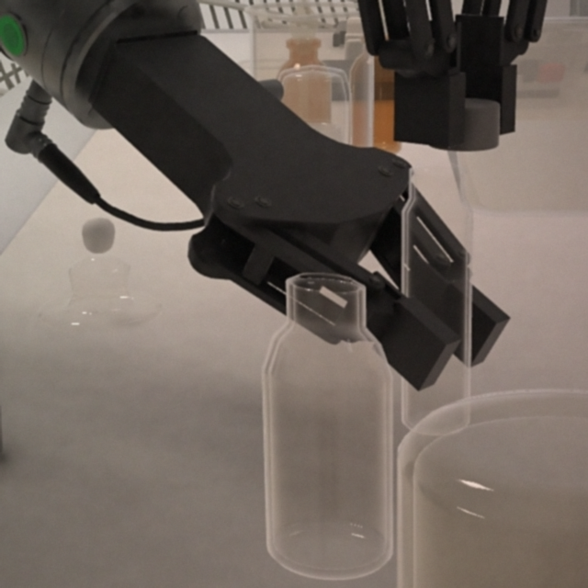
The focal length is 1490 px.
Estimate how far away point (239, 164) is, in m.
0.442
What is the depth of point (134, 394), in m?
0.504
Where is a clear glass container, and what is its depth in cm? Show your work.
Pixel: (344, 434)
Edges: (324, 273), (332, 579)
Apparent size = √((332 - 324)² + (579 - 273)²) = 306 px
Real size ≈ 7.6 cm
Depth = focal length · real size / apparent size = 1490 · 7.6 / 306 = 37.0 cm
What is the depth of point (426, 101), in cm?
40.4
